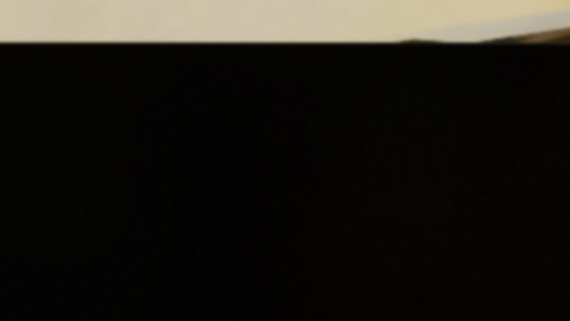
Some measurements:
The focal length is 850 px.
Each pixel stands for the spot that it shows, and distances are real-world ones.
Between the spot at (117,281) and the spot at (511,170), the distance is 3.9 cm.
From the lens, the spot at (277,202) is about 8.0 cm away.
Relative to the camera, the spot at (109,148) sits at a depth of 7.9 cm.
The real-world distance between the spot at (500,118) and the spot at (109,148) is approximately 3.8 cm.
